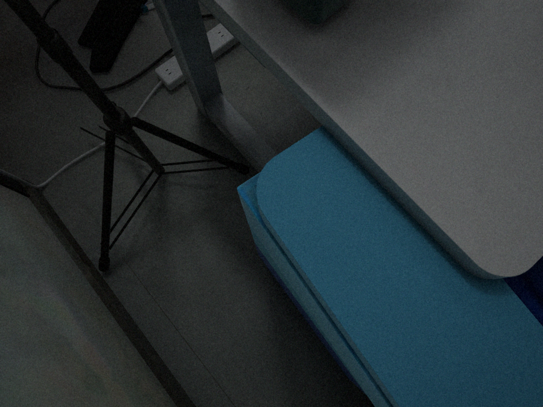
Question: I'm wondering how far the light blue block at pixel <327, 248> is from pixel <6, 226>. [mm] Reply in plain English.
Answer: The distance is about 567 mm.

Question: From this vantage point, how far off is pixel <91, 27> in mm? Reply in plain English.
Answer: 990 mm or so.

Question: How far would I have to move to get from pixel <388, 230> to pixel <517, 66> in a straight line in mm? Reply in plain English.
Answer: 193 mm

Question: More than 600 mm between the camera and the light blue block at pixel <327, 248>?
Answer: No.

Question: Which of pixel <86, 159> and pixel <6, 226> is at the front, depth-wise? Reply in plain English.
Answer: Pixel <6, 226> is closest.

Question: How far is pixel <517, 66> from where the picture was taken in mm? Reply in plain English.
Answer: Its depth is about 361 mm.

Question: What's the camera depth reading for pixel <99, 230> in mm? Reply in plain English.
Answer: Somewhere near 867 mm.

